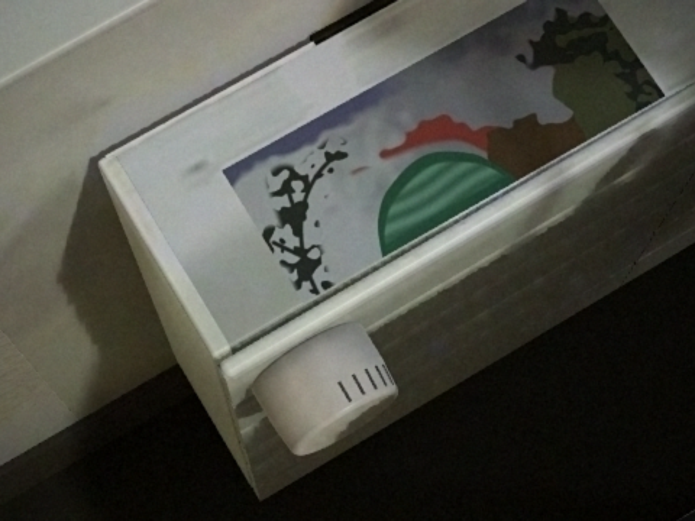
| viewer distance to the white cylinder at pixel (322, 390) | 81 cm |
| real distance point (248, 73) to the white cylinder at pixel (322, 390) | 16 cm |
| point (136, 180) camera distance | 83 cm |
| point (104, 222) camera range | 94 cm |
